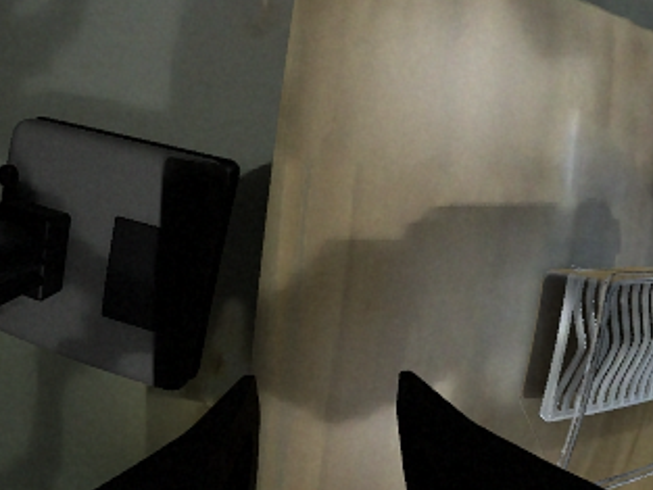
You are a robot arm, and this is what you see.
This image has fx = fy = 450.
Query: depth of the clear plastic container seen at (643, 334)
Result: 0.153 m
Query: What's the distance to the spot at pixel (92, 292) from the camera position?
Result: 0.771 m
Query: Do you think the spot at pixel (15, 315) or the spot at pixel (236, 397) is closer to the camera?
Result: The spot at pixel (236, 397)
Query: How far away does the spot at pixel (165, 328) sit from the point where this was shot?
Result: 0.786 m
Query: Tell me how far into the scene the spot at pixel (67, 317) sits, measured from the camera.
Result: 0.776 m
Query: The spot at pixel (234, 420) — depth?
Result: 0.082 m
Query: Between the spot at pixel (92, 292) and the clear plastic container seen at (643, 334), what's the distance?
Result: 0.848 m
